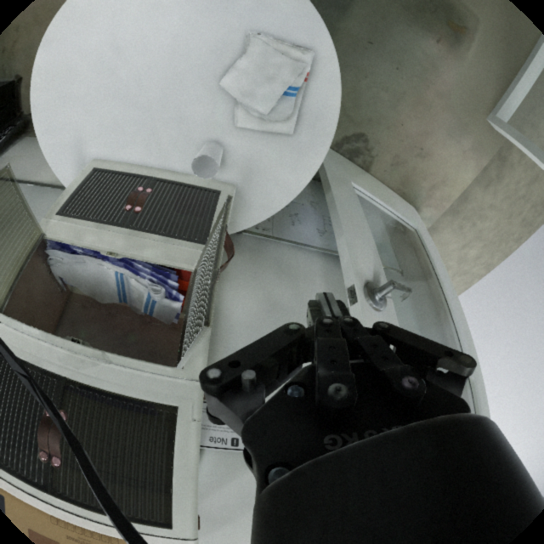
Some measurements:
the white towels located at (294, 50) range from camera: 36.8 centimeters
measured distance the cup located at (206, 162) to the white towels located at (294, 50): 34.9 centimeters
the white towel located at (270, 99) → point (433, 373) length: 56.7 centimeters
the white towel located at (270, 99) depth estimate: 45.7 centimeters
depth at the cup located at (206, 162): 57.9 centimeters
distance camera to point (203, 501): 43.6 centimeters
